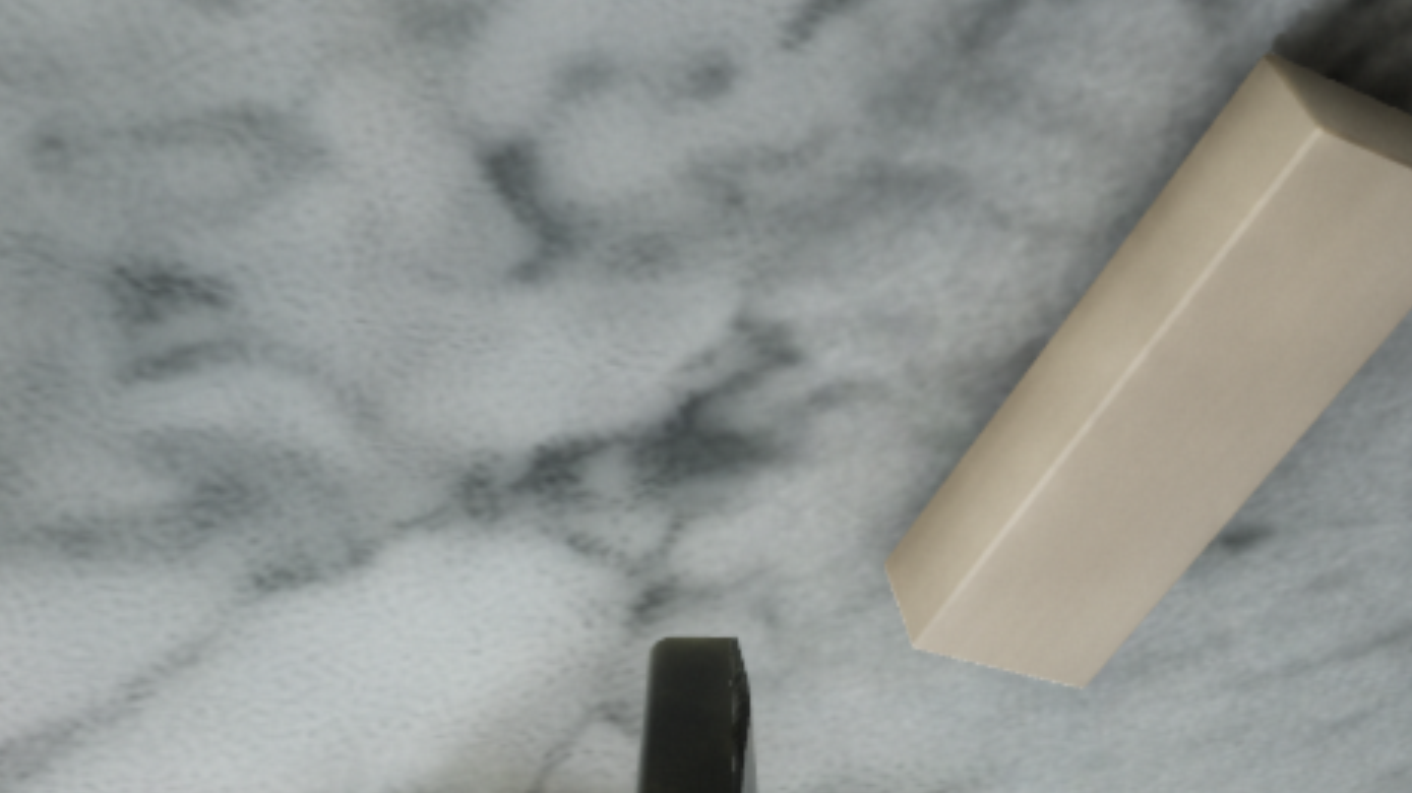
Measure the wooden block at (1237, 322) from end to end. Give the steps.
Real span: about 7.6 cm
Edge pixels: (981, 664), (1397, 109)
Span in the image = sqrt((1397 - 981)^2 + (664 - 109)^2) = 694 px
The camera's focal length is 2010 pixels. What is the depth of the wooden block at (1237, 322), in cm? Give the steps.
Depth = focal length * real span / span in the image = 2010 * 7.6 / 694 = 22.0 cm
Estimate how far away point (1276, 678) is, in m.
0.269
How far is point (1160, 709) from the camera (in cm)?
26.9
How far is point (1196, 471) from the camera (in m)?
0.217
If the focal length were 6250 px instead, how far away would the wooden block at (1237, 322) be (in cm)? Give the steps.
Depth = focal length * real span / span in the image = 6250 * 7.6 / 694 = 68.4 cm
